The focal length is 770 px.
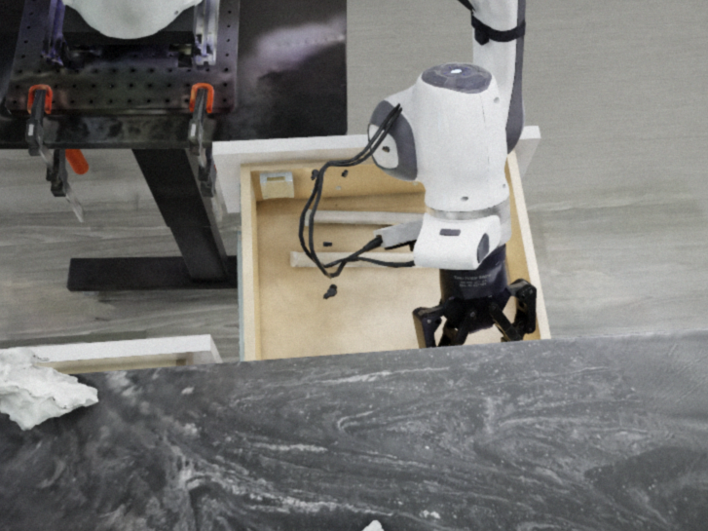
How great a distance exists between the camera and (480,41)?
80.2 centimetres

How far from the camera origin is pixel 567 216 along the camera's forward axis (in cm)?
184.3

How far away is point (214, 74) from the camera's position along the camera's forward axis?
1053 millimetres

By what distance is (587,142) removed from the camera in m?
1.927

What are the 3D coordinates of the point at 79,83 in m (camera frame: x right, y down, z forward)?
(-0.371, -0.246, 1.042)

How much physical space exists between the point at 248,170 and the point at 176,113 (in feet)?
0.524

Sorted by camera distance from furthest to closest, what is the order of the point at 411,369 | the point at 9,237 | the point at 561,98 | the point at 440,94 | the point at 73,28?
the point at 561,98, the point at 9,237, the point at 73,28, the point at 411,369, the point at 440,94

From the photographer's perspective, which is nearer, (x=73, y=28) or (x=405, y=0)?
(x=73, y=28)

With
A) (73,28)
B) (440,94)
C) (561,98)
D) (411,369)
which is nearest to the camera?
(440,94)

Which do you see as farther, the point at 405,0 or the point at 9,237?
the point at 405,0

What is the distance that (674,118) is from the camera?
196.4 centimetres

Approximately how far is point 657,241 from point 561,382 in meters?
1.163

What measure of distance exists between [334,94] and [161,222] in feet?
2.852

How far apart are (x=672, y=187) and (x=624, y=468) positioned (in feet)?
4.247

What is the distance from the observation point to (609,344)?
31.83 inches

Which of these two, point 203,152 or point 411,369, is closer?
point 411,369

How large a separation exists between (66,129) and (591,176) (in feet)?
4.237

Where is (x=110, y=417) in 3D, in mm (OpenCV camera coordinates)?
(-240, 150, 763)

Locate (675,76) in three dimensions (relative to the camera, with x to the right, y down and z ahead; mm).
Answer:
(837, -492, 2016)

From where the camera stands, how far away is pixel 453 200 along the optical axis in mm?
767

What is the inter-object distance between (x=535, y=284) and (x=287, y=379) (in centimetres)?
32.2

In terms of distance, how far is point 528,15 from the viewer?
2083 millimetres

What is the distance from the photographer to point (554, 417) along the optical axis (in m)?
0.776
